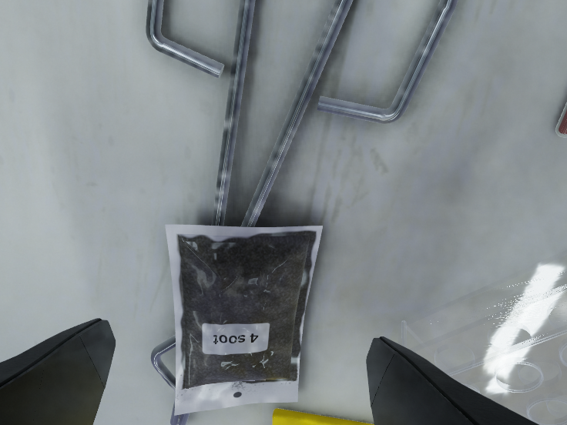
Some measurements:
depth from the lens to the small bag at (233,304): 19 centimetres
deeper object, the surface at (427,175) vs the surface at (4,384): The surface at (427,175)
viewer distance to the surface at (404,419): 12 centimetres
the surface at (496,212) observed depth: 17 centimetres
